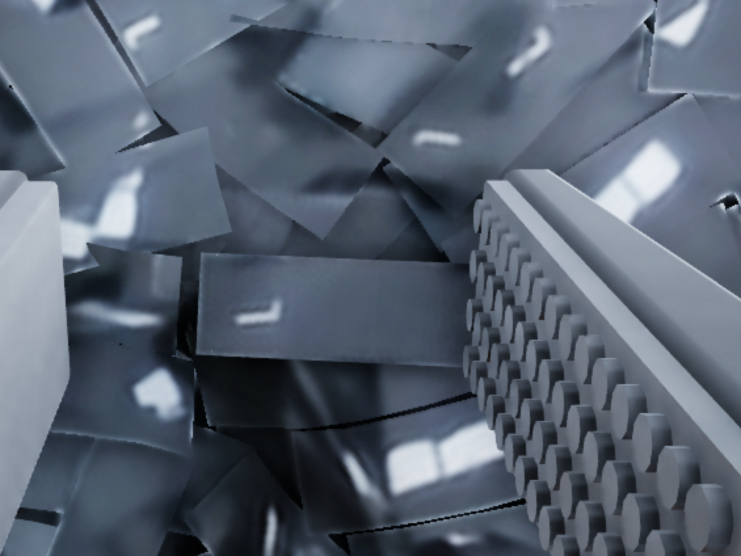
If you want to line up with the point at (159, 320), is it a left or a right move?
Left

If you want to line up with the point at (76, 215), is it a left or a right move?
Left

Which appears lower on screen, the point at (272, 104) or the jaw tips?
The jaw tips

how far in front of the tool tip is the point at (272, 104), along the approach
1.8cm

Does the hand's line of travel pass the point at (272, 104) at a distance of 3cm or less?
Yes

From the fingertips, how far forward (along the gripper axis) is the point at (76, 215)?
1.5cm

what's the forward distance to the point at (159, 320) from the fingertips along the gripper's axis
1.1cm

